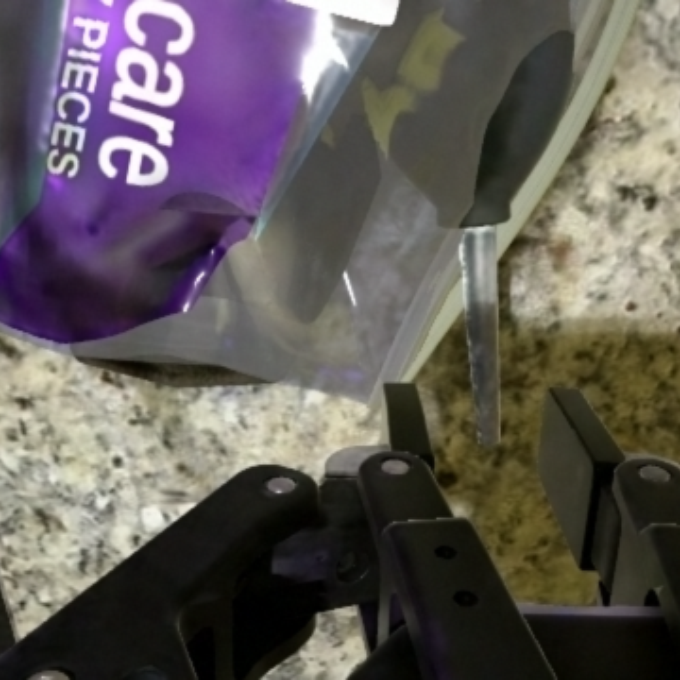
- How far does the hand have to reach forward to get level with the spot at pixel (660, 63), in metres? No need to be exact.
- 0.07 metres
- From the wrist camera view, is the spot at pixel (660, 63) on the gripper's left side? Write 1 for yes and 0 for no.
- 0
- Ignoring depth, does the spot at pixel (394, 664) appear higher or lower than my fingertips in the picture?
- lower
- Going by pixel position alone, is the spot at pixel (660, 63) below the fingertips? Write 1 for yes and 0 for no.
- 0
